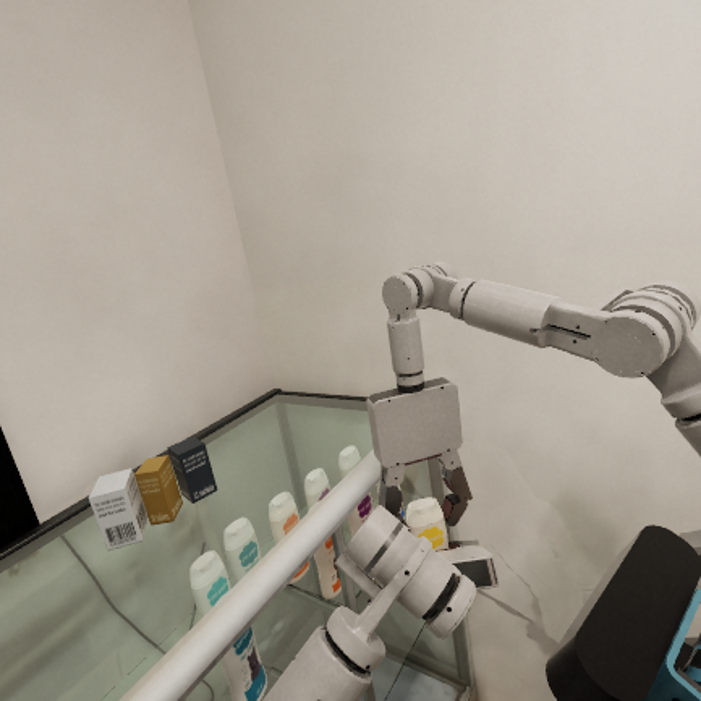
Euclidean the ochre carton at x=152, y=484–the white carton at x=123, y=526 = 8 centimeters
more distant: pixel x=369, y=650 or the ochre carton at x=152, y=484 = the ochre carton at x=152, y=484
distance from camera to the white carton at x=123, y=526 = 82 centimeters
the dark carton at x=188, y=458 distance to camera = 92 centimeters
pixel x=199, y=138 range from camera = 128 centimeters
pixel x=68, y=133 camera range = 99 centimeters
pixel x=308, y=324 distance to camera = 137 centimeters
